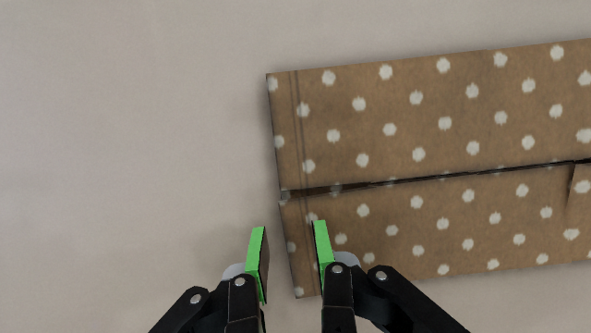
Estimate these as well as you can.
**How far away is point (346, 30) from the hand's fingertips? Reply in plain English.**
About 138 millimetres straight-line.

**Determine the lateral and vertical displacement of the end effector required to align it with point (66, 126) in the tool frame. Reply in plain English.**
Move 147 millimetres to the left and 66 millimetres up.

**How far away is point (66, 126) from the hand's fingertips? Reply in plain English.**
About 166 millimetres straight-line.

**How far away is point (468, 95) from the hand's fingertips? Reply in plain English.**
About 146 millimetres straight-line.

